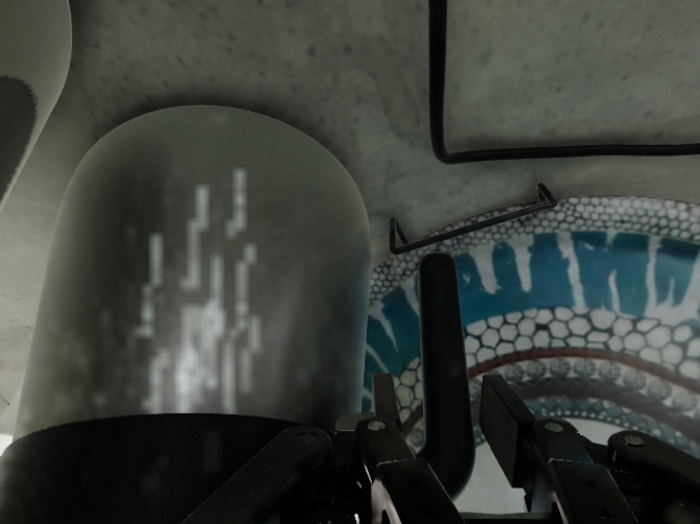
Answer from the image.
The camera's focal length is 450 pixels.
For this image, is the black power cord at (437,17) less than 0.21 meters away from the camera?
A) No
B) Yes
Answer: B
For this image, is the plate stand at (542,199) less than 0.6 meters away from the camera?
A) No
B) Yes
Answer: B
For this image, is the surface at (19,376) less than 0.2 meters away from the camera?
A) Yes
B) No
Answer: B
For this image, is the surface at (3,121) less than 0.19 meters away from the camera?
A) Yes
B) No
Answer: A
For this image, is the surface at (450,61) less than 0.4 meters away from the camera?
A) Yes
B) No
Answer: A
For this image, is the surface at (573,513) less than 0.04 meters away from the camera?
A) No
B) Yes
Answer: A
